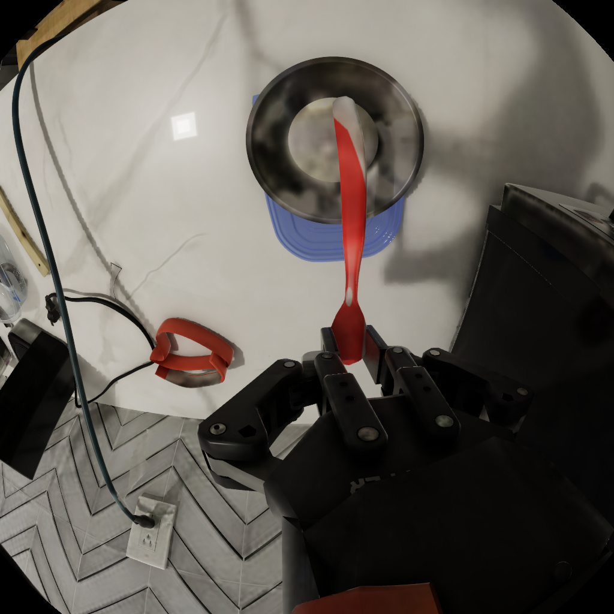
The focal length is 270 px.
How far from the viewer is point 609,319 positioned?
87mm

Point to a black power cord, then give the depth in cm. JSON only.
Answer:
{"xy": [98, 300], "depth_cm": 28.0}

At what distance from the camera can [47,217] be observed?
0.219 meters

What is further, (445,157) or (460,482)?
(445,157)

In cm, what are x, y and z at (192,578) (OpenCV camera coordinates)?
(-17.0, 40.4, 22.9)

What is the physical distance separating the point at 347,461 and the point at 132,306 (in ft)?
1.120

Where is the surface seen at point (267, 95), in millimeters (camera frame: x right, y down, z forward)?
(-27, -145, 144)

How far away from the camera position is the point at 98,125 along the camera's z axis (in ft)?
0.550

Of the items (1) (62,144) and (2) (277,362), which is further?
(1) (62,144)

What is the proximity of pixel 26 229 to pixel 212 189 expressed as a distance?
308 millimetres

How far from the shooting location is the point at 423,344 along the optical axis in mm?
343

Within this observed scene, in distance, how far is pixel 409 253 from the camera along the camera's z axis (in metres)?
0.263

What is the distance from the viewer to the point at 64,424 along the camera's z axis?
41.2 centimetres

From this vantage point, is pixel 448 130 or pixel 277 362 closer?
pixel 277 362

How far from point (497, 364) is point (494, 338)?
27 mm

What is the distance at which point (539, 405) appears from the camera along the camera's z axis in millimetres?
150

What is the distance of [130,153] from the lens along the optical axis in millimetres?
192

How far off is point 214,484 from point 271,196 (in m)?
0.439

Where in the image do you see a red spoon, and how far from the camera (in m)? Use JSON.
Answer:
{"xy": [354, 333], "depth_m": 0.164}

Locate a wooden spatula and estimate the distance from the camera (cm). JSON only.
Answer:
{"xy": [28, 247], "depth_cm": 23.0}
